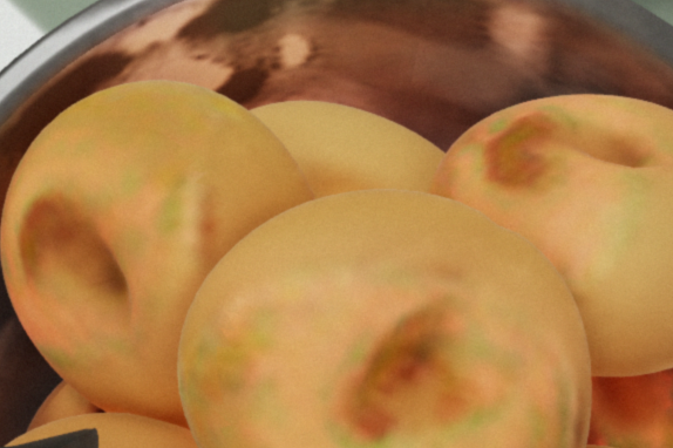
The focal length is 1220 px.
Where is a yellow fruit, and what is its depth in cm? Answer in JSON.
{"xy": [346, 378], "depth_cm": 24.5}
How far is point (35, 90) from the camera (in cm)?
31.5
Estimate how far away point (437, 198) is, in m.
0.27
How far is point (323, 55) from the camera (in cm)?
36.7
